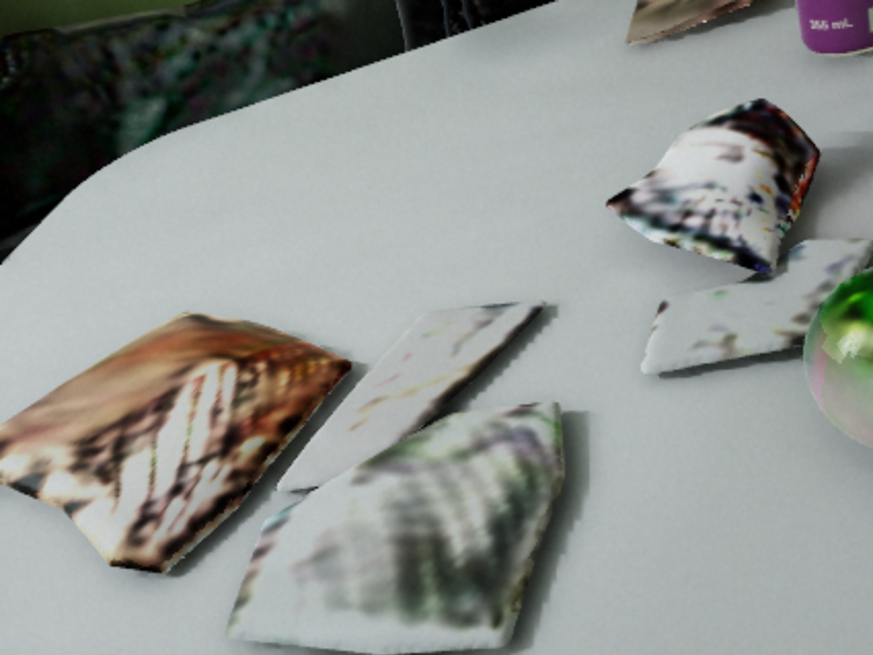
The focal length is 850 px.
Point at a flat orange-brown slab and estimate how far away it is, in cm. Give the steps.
Location: (202, 403)
Edge pixels: (73, 522), (240, 318)
Span in pixels = sqrt((240 - 73)^2 + (522 - 318)^2) = 264 px
Actual span ≈ 14.4 cm
Depth = focal length * actual span / span in pixels = 850 * 14.4 / 264 = 46.4 cm
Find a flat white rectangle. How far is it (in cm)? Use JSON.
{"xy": [368, 428], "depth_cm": 39.0}
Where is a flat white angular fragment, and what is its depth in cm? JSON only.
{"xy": [442, 526], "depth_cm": 31.9}
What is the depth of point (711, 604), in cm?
26.9
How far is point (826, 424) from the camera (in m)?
0.311
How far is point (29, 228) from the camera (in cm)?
146.4
